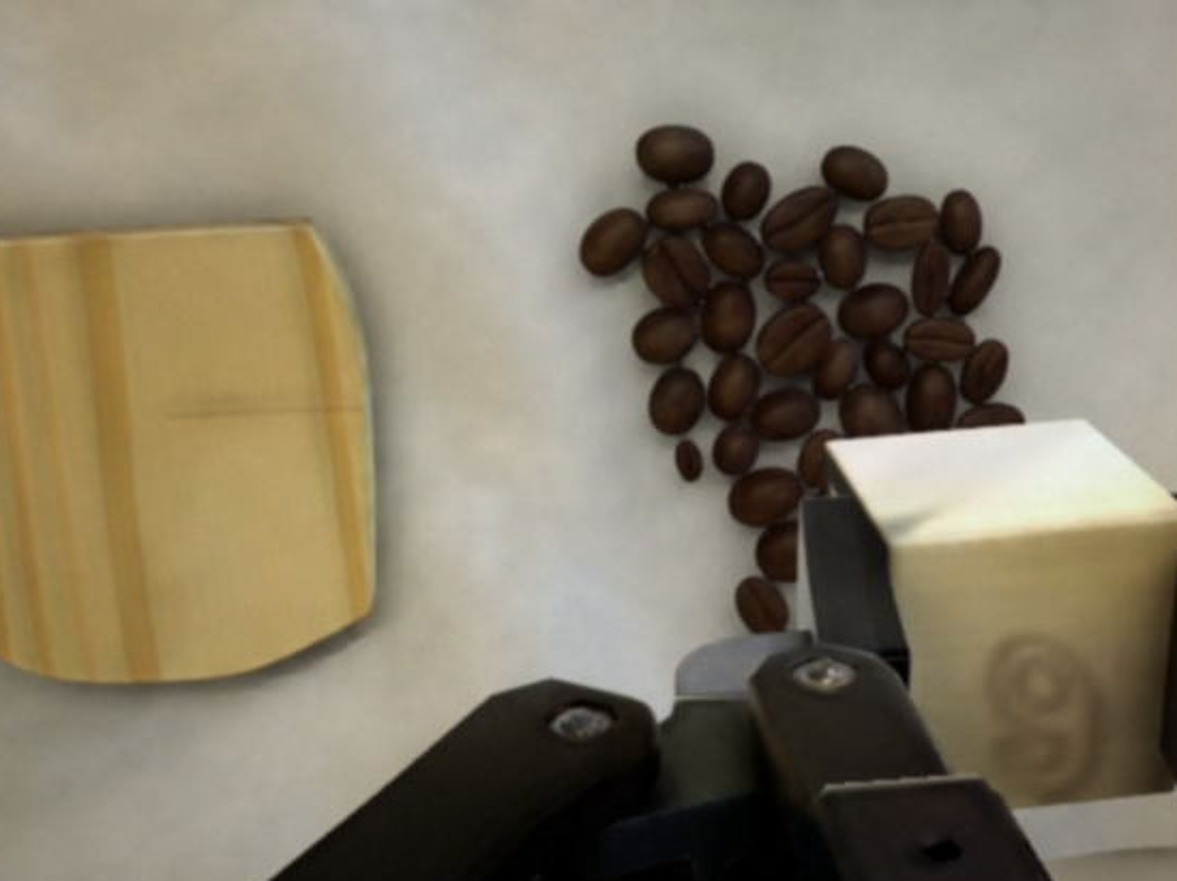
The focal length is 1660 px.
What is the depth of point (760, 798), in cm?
12.0
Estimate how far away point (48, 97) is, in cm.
23.1
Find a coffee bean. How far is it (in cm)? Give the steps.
Position in the image: (978, 264)
Edge pixels: (954, 314), (994, 247)
Apparent span = sqrt((994 - 954)^2 + (314 - 247)^2) = 78 px
True span: about 1.1 cm
Depth = focal length * true span / apparent span = 1660 * 1.1 / 78 = 23.4 cm
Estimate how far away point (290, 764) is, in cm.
26.6
